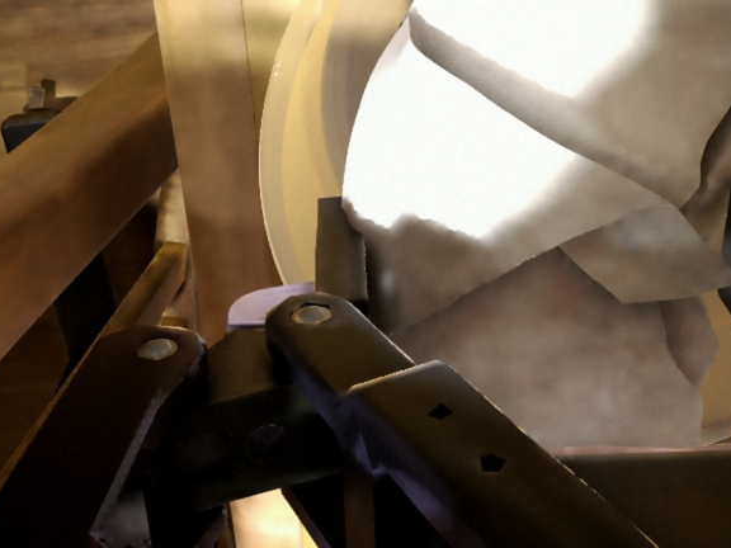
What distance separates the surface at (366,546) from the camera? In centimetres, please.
10.7 centimetres

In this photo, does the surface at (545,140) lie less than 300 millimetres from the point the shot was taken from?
yes

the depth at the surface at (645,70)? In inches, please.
5.8 inches

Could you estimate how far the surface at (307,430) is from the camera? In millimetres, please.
123 millimetres

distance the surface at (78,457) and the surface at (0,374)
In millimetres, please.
1214 millimetres

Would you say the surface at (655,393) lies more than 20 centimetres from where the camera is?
no

